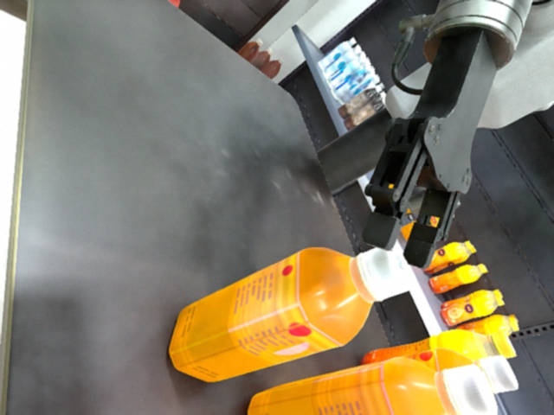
the brown bottle located at (360, 99) range from camera	153.1 cm
the point at (56, 360) camera distance	22.2 cm
the yellow capped juice bottle located at (454, 314) or the point at (479, 391) farther away	the yellow capped juice bottle located at (454, 314)
relative depth the point at (240, 86) wrt the point at (468, 341)	22.6 cm
nearer the camera, the point at (501, 61) or the point at (544, 155)	the point at (501, 61)
